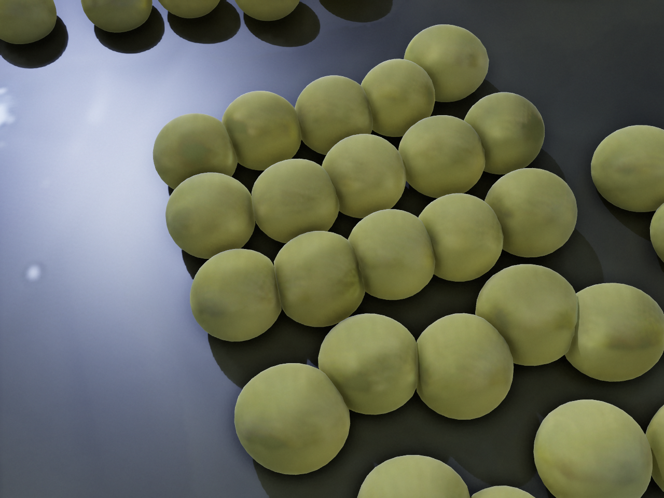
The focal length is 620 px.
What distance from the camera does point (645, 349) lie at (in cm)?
18.4

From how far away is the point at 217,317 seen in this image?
19.4 centimetres

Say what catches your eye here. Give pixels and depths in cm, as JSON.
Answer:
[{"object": "dough ball", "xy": [616, 348], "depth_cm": 18.3}]

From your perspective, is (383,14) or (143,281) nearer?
(143,281)

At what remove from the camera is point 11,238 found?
23.6 centimetres

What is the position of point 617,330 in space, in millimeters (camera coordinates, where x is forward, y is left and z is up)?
(183, -85, -24)

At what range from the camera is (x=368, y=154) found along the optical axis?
0.719ft

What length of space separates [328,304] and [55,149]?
144 mm

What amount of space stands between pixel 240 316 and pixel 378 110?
10.0cm

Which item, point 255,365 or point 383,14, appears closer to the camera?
point 255,365

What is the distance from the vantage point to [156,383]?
0.203m

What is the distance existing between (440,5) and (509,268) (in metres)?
0.162

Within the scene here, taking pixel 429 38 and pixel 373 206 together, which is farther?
pixel 429 38

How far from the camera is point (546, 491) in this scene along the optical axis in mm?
182

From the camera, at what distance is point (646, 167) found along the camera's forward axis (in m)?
0.217

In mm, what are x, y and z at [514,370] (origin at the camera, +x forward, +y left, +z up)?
(202, -60, -40)

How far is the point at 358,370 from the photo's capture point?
0.589 ft

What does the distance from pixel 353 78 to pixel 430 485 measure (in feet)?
0.593
